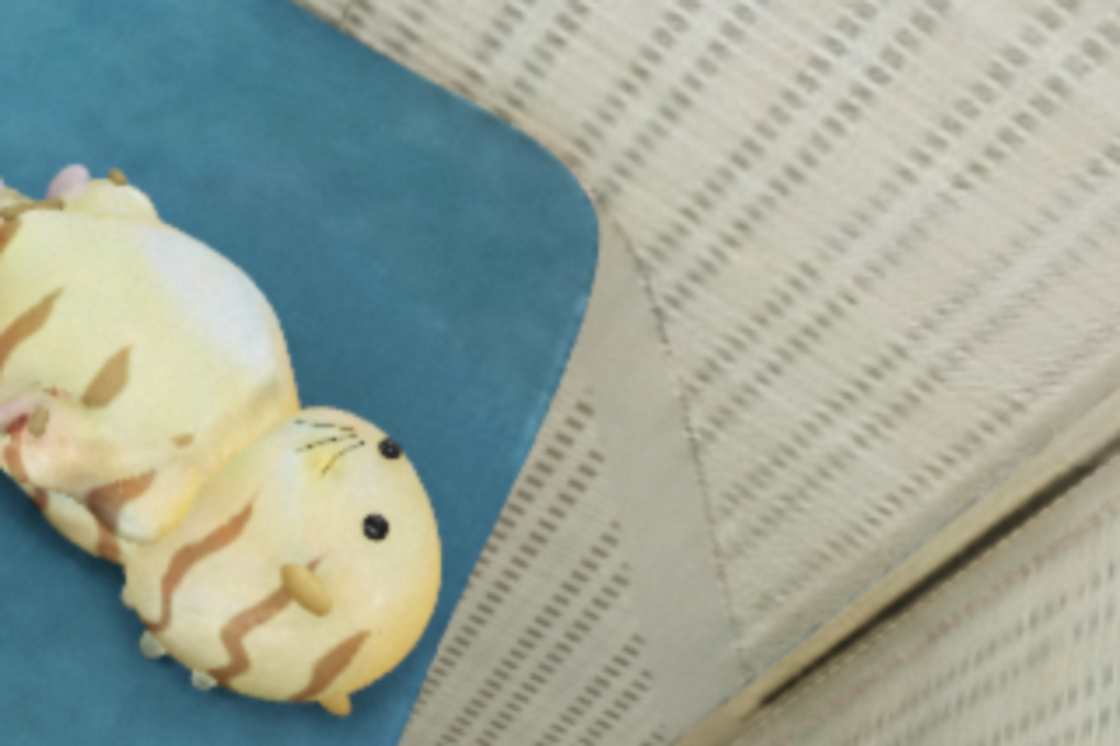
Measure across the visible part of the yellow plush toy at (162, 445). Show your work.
Actual size ≈ 10.3 cm
Edge pixels: (69, 538), (279, 330)
Size in the image = √((279 − 69)² + (538 − 330)²) = 296 px
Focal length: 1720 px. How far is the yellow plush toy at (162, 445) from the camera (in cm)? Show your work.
Distance from the camera = focal length × actual size ÷ size in the image = 1720 × 10.3 ÷ 296 = 59.9 cm
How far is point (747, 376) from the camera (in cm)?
94.2
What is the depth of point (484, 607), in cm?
117.1
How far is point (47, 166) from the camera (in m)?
0.719
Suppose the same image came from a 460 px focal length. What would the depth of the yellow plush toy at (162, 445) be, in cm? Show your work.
Distance from the camera = focal length × actual size ÷ size in the image = 460 × 10.3 ÷ 296 = 16.0 cm
